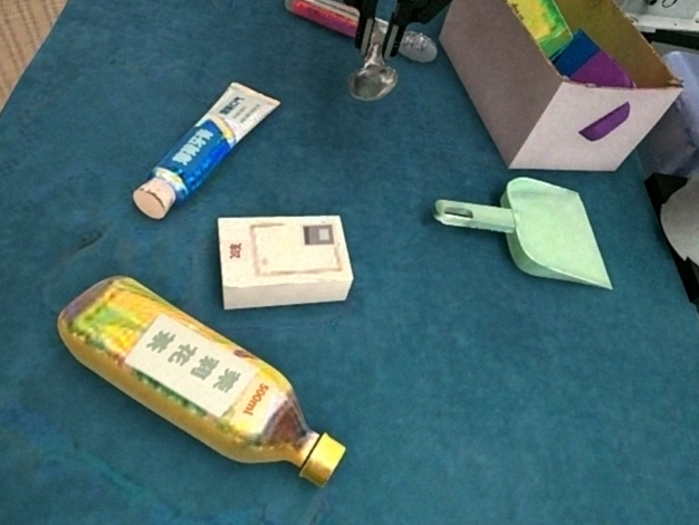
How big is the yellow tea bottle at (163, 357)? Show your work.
Physical size ~ 19.0 cm
Edge pixels: (72, 300), (311, 451)
Size in pixels = sqrt((311 - 72)**2 + (451 - 300)**2) = 283 px
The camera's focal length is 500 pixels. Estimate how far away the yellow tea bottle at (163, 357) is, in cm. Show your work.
Distance from the camera = focal length * physical size / size in pixels = 500 * 19.0 / 283 = 33.6 cm
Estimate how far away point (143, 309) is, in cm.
34.6
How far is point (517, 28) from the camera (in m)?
0.532
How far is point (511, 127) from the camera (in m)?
0.565
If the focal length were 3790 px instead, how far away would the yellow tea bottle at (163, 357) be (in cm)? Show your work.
Distance from the camera = focal length * physical size / size in pixels = 3790 * 19.0 / 283 = 254.5 cm
